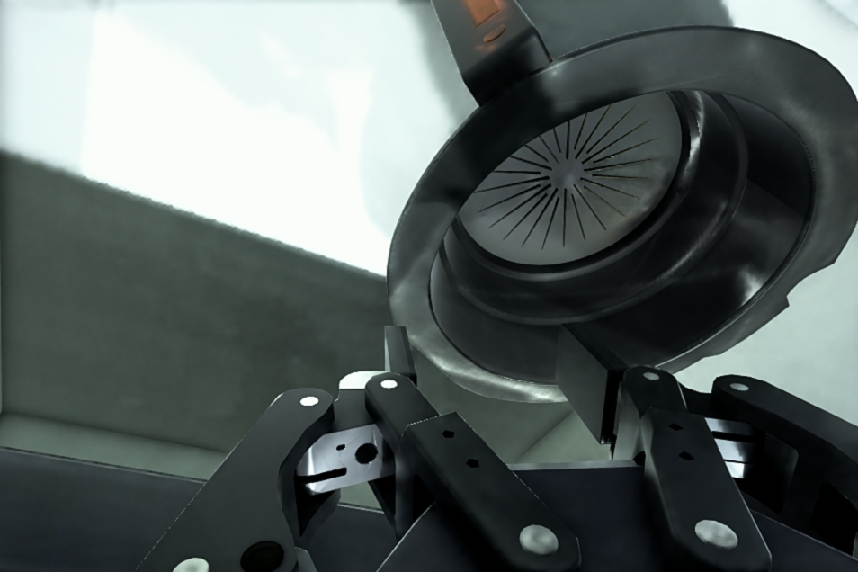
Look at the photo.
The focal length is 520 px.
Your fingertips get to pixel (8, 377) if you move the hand 0.287 meters to the left, 0.094 meters down and 0.176 meters forward.
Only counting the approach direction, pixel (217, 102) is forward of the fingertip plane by 0.101 meters.
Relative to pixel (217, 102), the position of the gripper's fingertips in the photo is lower.
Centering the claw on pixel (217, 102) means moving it 0.107 meters to the left and 0.082 meters up.
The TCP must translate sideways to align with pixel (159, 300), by 0.167 meters to the left.
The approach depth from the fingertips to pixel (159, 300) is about 0.150 meters.
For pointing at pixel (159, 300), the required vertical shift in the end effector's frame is down.
